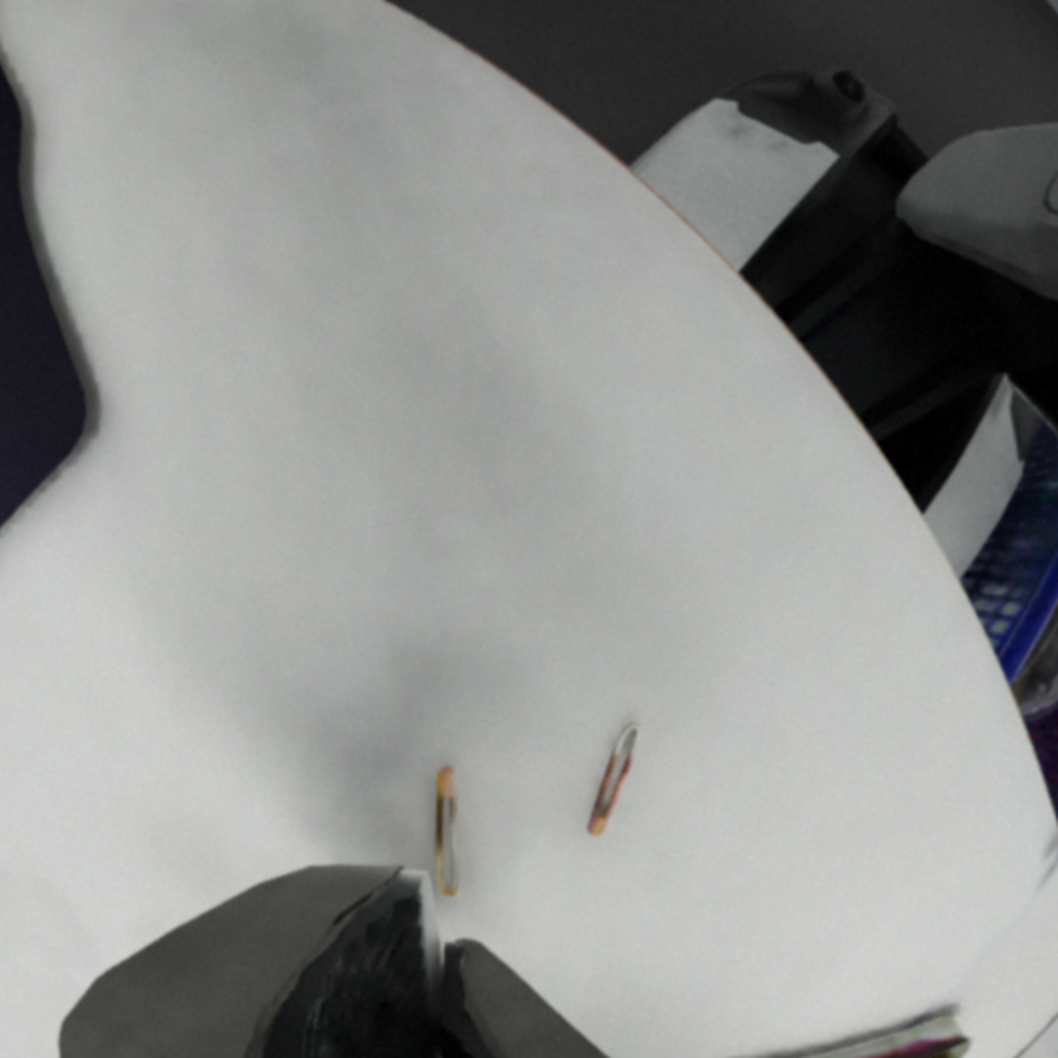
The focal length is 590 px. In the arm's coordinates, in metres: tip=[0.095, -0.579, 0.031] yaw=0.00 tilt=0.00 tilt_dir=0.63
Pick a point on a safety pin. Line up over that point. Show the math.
Safety pin: pixel (443, 780)
Spot straight below the gripper: (451, 841)
Offset right in the picture ≈ -0.001 m
Offset up in the picture ≈ 0.013 m
Picture right, in the arm's axes = (cos(yaw), sin(yaw)) = (cos(0.00), sin(0.00)) = (1.000, 0.000)
Picture up, in the arm's axes = (-sin(yaw), cos(yaw)) = (0.000, 1.000)
Move = offset right × picture right + offset up × picture up = -0.001 × (1.000, 0.000) + 0.013 × (0.000, 1.000) = (-0.001, 0.013) m
Target = tip + move = (0.095, -0.579) + (-0.001, 0.013) = (0.094, -0.566) m
Length of the move = √((-0.001)² + 0.013²) = 0.013 m
Already lined up (within 0.02 m)? 0.013 < 0.02, so yes
